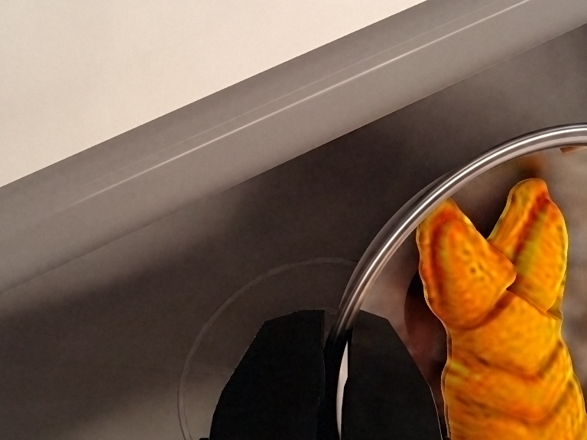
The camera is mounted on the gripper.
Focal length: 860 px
camera-to-orange-yellow toy at (x=528, y=381) distance: 17 cm
the point at (x=103, y=198) z distance from camera: 12 cm
point-to-point distance the point at (x=281, y=11)–the orange-yellow toy at (x=528, y=381): 9 cm
spatial distance the point at (x=553, y=263) to the point at (x=103, y=198): 10 cm
far object the point at (x=302, y=263) vs the point at (x=281, y=11): The point at (x=302, y=263)
the point at (x=553, y=263) camera depth: 17 cm
sensor-to-point at (x=171, y=135) distance: 12 cm
